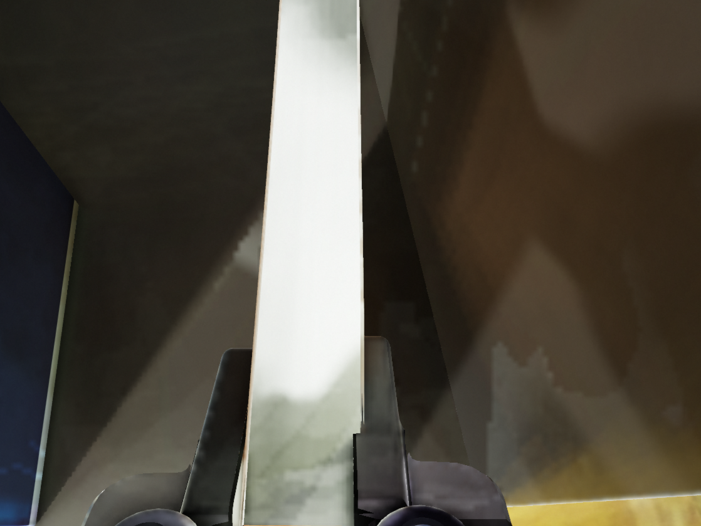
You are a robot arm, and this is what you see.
Question: Which lies at the greater depth: the point at 538,9 or the thin book near 293,501?
Answer: The point at 538,9 sits farther back.

Question: depth of the point at 459,99
Answer: Somewhere near 10.1in.

Question: which is deeper the point at 166,301 or the point at 443,120
Answer: The point at 166,301 lies farther out.

Question: If I drew a straight line from the point at 538,9 to the thin book near 293,501, how long would it be?
Answer: About 6.0in apart.

Question: Depth comparison between the point at 80,445 and the point at 431,501: which is farther?
Answer: The point at 80,445 is the more distant one.

Question: I need to know if the point at 15,34 is closer than 40in to the camera. Answer yes or no.
Answer: yes

Question: Between the point at 459,99 and the point at 80,445, what's the distance?
Answer: 9.9in

